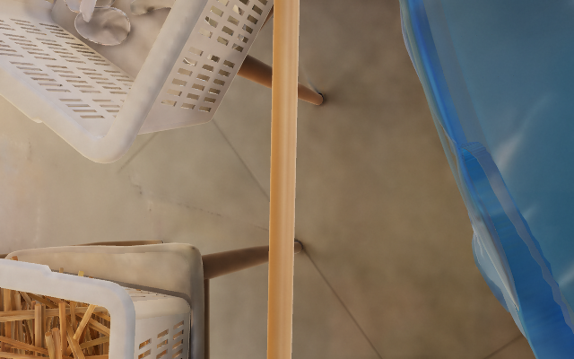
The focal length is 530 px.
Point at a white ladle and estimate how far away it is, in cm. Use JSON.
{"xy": [113, 31], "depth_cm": 74.7}
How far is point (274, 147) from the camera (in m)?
0.139
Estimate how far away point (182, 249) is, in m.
0.707
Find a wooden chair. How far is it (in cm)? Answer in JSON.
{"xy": [173, 275], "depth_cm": 70.9}
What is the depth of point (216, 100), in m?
0.675
